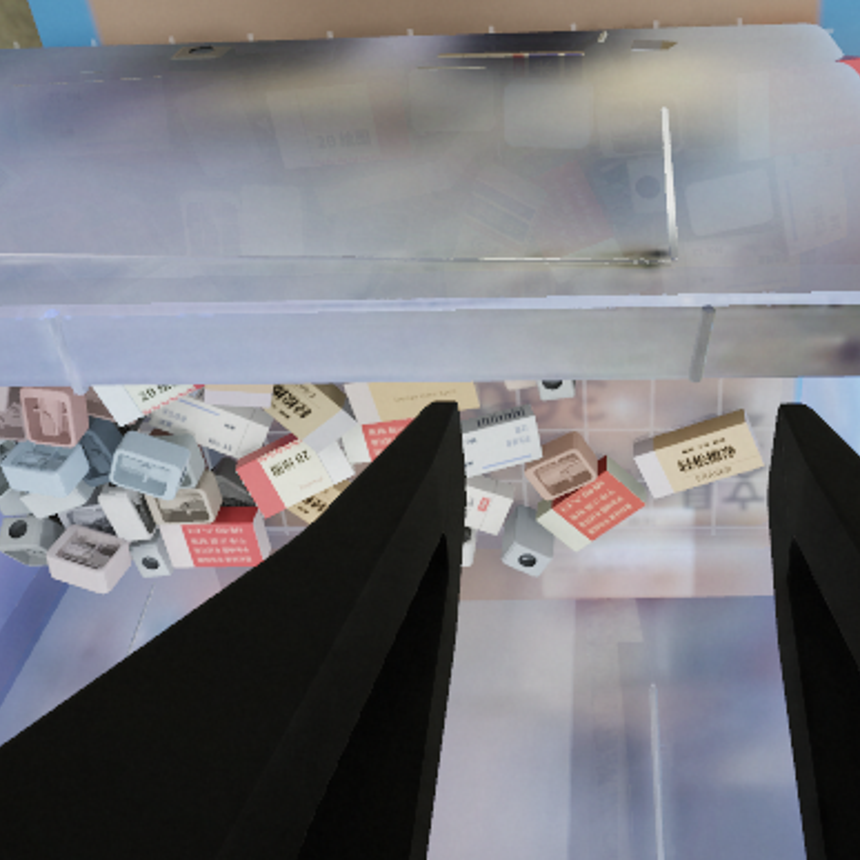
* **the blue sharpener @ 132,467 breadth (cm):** 3.0
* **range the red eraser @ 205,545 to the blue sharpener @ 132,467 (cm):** 5.8
